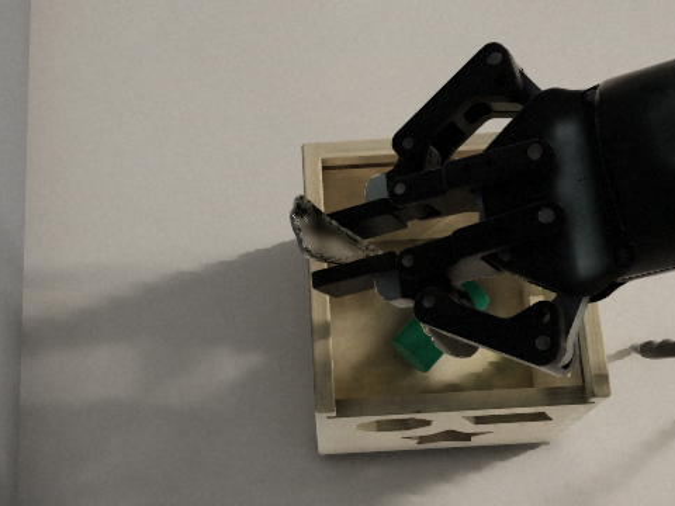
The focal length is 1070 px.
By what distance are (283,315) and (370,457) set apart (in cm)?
10.2

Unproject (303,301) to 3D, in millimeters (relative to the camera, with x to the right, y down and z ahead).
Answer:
(-22, 30, 666)

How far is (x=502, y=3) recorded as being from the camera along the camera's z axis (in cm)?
73.4

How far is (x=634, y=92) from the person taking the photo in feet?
1.220

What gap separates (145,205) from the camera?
2.250 ft

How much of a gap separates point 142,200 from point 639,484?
352mm

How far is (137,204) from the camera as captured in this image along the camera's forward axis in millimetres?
686

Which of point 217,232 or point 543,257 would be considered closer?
point 543,257

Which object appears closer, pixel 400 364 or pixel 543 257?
pixel 543 257

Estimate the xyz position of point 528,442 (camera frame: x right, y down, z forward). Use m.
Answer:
(0.113, 0.112, 0.635)

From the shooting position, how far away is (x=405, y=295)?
41.8 centimetres

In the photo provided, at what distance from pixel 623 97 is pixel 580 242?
0.054 meters

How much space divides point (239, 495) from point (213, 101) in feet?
0.846

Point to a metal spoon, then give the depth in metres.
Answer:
(317,246), 0.414 metres

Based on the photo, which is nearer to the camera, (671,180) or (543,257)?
(671,180)

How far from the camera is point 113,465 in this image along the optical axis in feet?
2.079

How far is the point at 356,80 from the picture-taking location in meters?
0.715

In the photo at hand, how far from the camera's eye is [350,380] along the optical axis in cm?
64.5
